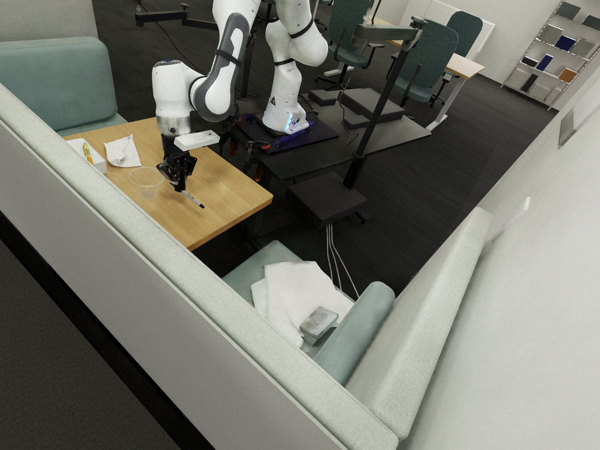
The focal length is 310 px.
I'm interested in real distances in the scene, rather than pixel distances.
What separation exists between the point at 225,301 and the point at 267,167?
83.1 centimetres

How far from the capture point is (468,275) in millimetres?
634

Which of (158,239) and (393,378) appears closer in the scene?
(393,378)

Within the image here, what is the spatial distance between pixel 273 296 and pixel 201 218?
1.306 ft

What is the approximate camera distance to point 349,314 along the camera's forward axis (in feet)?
2.999

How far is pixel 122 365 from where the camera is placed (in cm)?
133.4

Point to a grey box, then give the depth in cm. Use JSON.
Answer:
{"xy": [324, 317], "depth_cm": 112.2}

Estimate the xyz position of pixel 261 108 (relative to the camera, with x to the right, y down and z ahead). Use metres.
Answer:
(-0.190, -0.580, 1.565)

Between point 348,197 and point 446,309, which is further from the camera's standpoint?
point 348,197

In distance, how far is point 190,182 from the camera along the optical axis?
111.4cm

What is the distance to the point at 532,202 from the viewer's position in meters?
0.777

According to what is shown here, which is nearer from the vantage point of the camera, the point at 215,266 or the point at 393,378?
the point at 393,378

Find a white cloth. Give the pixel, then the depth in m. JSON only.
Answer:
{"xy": [124, 151], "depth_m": 1.127}

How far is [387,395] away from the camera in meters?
0.428

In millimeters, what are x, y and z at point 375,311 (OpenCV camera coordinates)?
(222, 254, 922)

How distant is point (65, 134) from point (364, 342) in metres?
1.664

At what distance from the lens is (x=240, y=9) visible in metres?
0.776

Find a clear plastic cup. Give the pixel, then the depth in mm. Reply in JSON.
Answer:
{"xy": [141, 177], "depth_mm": 1002}

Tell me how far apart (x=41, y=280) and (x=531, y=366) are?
73.82 inches

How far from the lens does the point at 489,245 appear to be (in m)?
0.866
